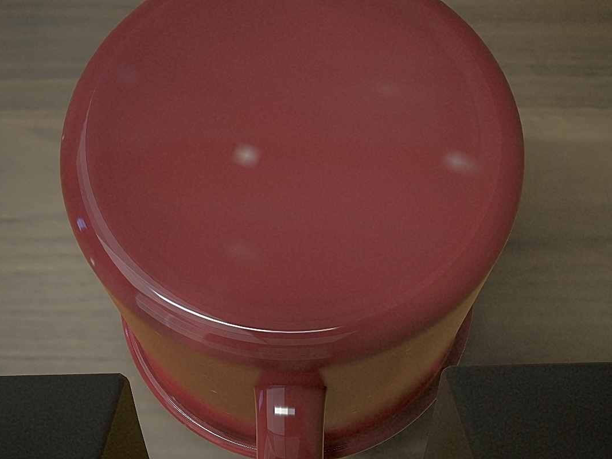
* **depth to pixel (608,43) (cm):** 27.8
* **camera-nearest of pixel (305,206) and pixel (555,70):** pixel (305,206)
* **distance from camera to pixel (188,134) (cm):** 13.9
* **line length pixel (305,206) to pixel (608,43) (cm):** 18.6
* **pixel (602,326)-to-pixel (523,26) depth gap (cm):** 4.3
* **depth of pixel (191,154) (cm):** 13.8
